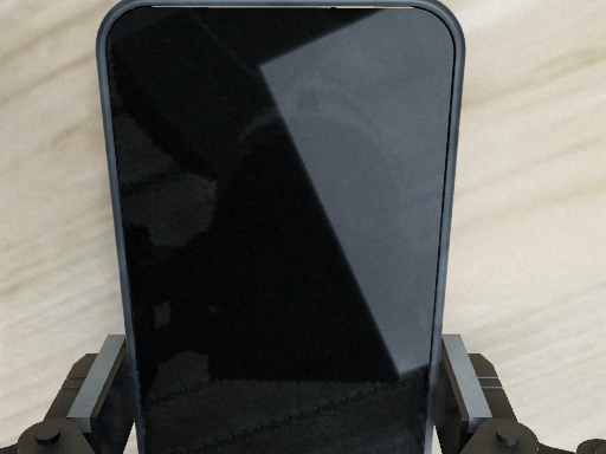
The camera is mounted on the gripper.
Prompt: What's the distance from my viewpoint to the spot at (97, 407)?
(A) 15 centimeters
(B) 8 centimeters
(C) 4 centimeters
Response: A

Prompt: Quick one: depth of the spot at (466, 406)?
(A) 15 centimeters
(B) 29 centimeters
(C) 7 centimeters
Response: A

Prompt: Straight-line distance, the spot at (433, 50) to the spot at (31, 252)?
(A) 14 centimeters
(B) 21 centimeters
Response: A

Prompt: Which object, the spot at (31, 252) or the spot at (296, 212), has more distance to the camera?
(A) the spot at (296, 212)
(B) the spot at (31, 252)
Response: B

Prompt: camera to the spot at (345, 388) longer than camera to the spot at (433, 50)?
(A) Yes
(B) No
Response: A

